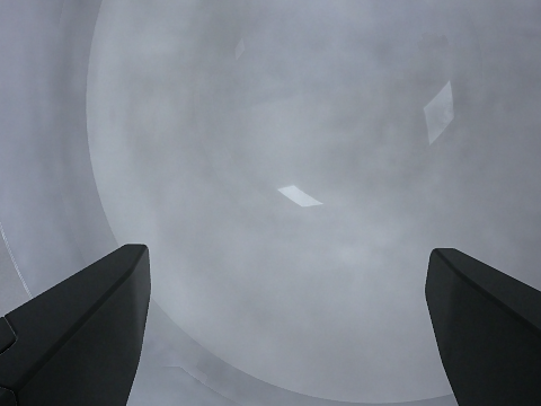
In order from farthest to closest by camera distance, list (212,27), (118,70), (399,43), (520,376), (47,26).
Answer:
1. (399,43)
2. (212,27)
3. (118,70)
4. (47,26)
5. (520,376)

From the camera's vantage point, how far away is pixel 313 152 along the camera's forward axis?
0.901 ft

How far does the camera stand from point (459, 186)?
0.27m

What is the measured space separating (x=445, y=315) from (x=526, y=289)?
0.053 ft

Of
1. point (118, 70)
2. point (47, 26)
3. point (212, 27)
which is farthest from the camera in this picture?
point (212, 27)

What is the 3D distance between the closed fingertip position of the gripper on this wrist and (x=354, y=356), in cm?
11.3

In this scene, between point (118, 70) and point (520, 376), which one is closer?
point (520, 376)

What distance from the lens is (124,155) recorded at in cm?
19.7

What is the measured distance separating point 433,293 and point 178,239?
12.5 cm

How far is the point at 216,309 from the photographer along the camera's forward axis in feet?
0.68

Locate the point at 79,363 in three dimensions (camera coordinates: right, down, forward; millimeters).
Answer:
(-24, 20, 76)

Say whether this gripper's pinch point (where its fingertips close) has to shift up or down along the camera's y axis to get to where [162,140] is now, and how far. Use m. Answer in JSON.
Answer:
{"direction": "up", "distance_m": 0.037}

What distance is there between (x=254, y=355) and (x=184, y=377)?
33 millimetres

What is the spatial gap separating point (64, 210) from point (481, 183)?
0.18 meters

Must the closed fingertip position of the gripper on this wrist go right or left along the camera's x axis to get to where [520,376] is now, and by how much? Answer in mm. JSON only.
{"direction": "right", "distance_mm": 30}

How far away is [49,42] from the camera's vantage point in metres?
0.14

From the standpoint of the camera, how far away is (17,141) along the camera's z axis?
141 mm

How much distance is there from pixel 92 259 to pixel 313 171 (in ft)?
0.46

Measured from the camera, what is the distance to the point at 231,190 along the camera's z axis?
259 millimetres

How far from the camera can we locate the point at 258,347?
0.661ft

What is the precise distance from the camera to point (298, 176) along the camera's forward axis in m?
0.27

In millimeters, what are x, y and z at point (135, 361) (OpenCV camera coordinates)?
(-22, 26, 100)

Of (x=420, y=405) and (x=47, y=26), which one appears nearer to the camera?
(x=47, y=26)

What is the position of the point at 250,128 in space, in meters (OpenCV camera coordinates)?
(-0.009, -0.033, 0.265)

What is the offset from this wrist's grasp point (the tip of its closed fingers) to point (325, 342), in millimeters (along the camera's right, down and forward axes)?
(17, 38, 108)

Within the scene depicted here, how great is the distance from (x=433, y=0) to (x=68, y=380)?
229mm

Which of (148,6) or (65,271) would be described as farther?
(148,6)
